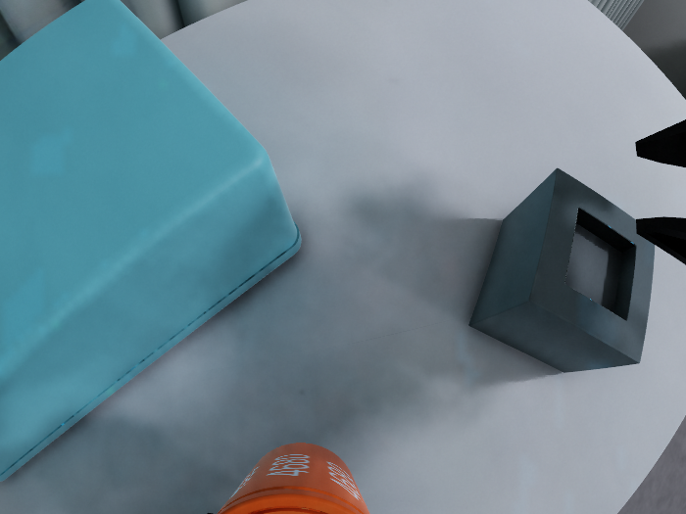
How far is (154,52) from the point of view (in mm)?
175

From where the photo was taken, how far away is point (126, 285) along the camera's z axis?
5.80 inches

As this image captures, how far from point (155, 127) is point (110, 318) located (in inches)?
3.69

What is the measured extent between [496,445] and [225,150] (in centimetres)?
24.5

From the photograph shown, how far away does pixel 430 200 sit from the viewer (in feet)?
0.914

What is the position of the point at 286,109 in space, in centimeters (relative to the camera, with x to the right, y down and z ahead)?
(-4.5, -12.2, 29.6)

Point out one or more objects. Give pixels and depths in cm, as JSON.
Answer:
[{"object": "blue box", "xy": [49, 265], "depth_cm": 13.3}]

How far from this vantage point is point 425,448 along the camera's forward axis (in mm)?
222

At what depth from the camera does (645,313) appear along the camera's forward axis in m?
0.179

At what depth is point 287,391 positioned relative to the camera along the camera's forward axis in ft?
0.747

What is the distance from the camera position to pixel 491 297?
231 millimetres

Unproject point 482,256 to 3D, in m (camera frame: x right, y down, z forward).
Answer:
(0.103, -0.001, 0.268)

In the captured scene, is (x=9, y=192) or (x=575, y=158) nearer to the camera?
(x=9, y=192)

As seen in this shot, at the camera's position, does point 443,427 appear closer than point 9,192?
No

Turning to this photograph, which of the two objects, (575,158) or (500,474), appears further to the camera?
(575,158)

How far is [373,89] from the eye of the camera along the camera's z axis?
0.310 meters

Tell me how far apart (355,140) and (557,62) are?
0.283 metres

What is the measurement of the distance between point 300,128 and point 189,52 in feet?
0.500
